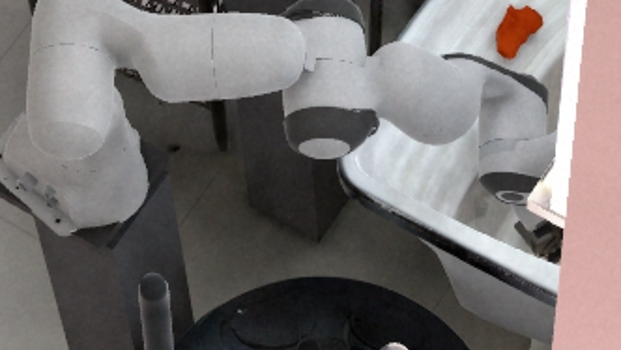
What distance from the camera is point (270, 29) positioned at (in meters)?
3.633

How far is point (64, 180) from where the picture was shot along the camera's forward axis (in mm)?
3897

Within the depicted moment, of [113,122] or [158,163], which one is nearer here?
[113,122]

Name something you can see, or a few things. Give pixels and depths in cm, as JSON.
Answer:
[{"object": "red cloth", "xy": [524, 23], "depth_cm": 416.7}]

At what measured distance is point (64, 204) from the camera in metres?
3.944

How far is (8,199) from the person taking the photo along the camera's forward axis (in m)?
4.004

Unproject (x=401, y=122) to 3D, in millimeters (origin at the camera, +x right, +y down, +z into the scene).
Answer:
(118, -68, 3749)

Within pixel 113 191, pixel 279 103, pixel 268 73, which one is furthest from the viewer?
pixel 279 103

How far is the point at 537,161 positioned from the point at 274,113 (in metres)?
0.709

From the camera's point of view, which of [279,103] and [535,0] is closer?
[535,0]

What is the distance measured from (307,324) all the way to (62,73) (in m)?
0.623

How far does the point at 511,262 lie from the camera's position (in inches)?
154.79

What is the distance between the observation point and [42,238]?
410.7 cm

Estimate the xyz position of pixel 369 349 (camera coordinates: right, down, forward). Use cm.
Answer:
(8.3, 24.4, 404.7)

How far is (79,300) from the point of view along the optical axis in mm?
4236

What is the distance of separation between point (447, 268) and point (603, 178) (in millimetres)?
1663

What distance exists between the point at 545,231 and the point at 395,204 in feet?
0.789

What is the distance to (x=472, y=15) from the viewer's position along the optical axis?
4176mm
